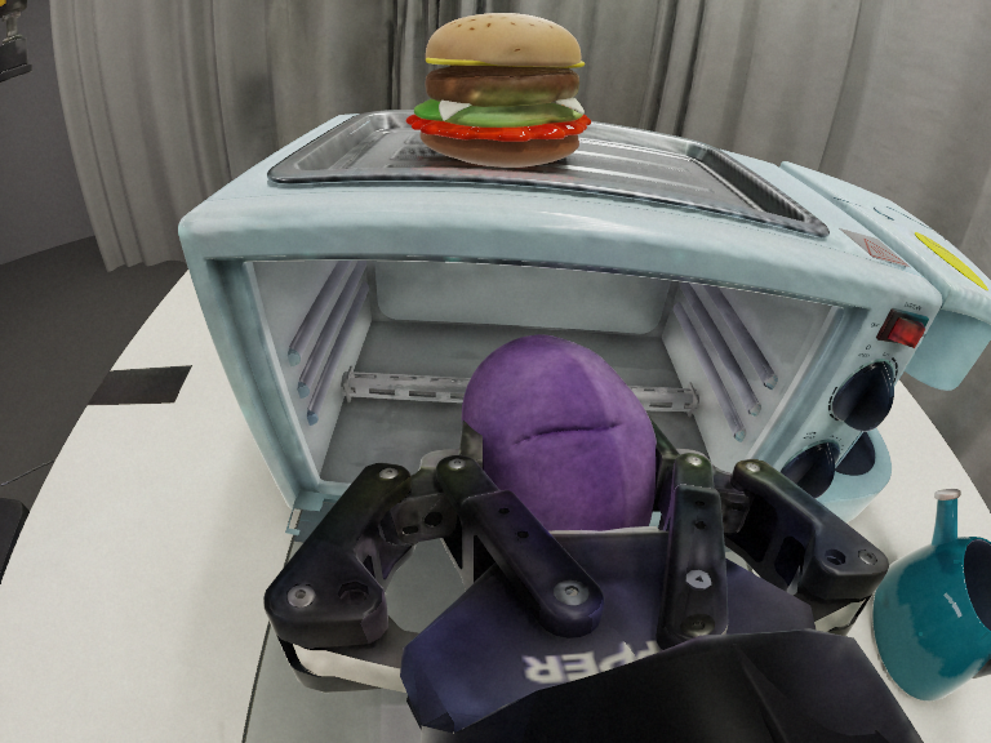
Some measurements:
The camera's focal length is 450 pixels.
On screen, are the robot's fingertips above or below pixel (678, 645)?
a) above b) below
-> a
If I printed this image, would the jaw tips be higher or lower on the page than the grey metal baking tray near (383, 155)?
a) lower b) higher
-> a
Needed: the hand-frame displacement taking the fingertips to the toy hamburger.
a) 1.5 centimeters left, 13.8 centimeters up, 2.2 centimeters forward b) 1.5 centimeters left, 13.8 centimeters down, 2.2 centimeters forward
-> a
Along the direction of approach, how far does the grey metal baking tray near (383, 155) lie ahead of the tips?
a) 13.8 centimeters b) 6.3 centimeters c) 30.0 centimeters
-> b
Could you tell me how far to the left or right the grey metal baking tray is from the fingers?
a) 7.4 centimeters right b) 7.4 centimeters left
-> b
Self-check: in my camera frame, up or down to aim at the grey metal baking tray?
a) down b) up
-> b
